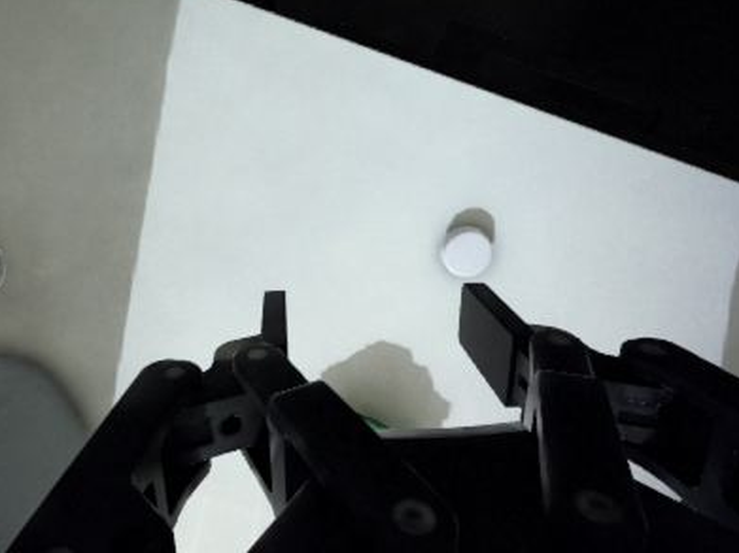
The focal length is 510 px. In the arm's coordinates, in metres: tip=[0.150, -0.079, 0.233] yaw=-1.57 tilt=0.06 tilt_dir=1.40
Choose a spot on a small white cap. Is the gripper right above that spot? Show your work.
Small white cap: at (475, 246)
Going straight down, the gripper lands at: (341, 208)
Offset right in the picture ~ 0.079 m
Offset up in the picture ~ -0.023 m
Picture right, in the arm's axes = (cos(yaw), sin(yaw)) = (cos(-1.57), sin(-1.57)) = (0.001, -1.000)
Picture up, in the arm's axes = (-sin(yaw), cos(yaw)) = (1.000, 0.001)
Move = offset right * picture right + offset up * picture up = 0.079 * (0.001, -1.000) + (-0.023) * (1.000, 0.001) = (-0.023, -0.079) m
New position = tip + move = (0.150, -0.079) + (-0.023, -0.079) = (0.127, -0.158) m
Distance to move = sqrt((-0.023)**2 + (-0.079)**2) = 0.082 m
Lined up (within 0.02 m)? 0.082 >= 0.02, so no
